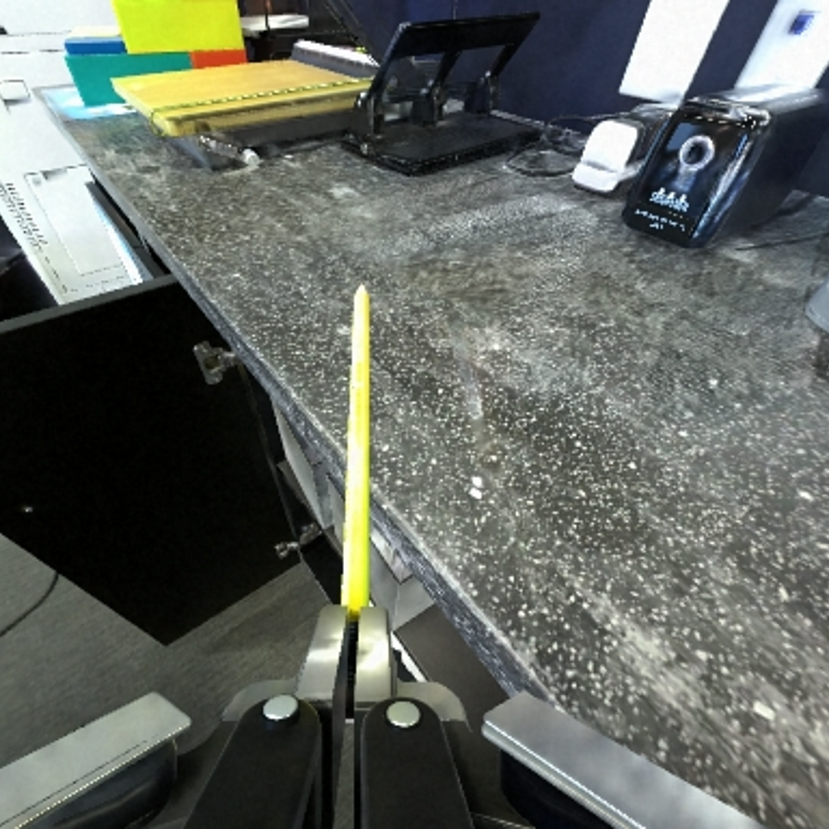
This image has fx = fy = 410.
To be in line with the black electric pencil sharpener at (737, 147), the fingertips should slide 27.2 cm right.
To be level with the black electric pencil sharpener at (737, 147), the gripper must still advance 19.6 cm.
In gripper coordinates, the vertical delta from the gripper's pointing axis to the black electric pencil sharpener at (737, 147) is 26.0 cm up.
